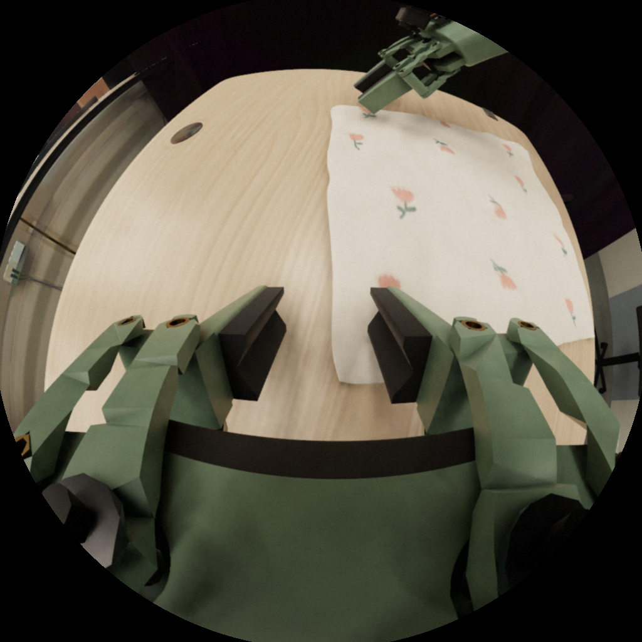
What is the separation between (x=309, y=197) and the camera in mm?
141

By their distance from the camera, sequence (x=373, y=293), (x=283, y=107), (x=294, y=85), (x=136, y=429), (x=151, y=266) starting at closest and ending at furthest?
(x=136, y=429) < (x=373, y=293) < (x=151, y=266) < (x=283, y=107) < (x=294, y=85)

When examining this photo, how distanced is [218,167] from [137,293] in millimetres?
128

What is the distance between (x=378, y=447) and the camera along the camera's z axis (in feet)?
0.07

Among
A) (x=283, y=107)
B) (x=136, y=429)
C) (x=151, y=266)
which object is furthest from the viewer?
(x=283, y=107)

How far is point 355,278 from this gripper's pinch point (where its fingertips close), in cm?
3.0

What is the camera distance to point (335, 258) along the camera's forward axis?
0.402ft

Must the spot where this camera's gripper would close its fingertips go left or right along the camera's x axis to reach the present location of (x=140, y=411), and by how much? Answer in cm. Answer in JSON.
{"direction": "left", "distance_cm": 2.4}

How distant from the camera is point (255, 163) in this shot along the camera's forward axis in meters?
0.15

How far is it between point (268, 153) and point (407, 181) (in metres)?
0.12

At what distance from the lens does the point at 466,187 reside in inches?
5.50

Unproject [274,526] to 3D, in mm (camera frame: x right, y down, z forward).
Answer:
(-4, 17, 13)

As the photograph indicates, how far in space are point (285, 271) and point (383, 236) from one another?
0.06m

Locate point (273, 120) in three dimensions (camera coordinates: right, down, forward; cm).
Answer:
(-5.1, -21.4, 17.1)

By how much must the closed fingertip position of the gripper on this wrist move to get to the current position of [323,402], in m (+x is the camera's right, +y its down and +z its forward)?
(-0.001, 0.048, 0.011)

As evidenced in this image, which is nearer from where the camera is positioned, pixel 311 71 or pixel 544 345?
pixel 544 345

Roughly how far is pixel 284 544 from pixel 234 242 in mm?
151

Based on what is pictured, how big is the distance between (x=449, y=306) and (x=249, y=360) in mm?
112

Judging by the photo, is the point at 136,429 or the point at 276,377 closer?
the point at 136,429

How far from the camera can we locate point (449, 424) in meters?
0.05

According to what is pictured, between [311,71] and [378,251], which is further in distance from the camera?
[311,71]

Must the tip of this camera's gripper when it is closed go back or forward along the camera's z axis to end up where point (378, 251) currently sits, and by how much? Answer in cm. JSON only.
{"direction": "forward", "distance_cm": 2.5}

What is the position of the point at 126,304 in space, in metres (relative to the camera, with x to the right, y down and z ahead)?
(-0.151, -0.013, 0.129)

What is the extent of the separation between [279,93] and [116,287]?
30.9 centimetres

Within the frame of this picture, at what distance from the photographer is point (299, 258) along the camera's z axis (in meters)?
0.13

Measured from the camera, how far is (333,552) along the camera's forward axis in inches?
0.44

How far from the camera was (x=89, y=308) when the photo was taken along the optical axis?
0.13m
